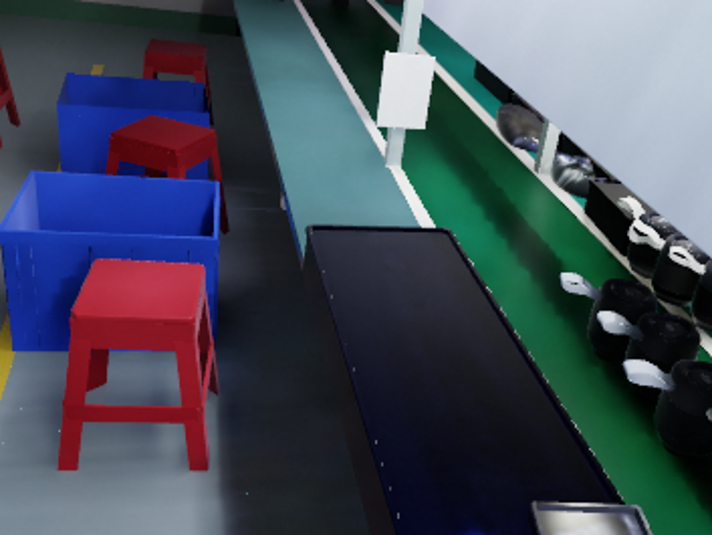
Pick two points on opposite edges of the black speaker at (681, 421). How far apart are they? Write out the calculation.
True span ~ 16.0 cm
Endpoints: (681, 361), (681, 458)
Span in the image = 458 - 361 = 97 px
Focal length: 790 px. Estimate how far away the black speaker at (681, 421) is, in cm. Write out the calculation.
Distance from the camera = focal length * true span / span in the image = 790 * 16.0 / 97 = 130.3 cm
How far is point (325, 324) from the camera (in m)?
1.391
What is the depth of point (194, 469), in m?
2.132
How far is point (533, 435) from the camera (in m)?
1.141
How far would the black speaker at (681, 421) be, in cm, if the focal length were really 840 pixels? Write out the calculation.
Distance from the camera = focal length * true span / span in the image = 840 * 16.0 / 97 = 138.6 cm
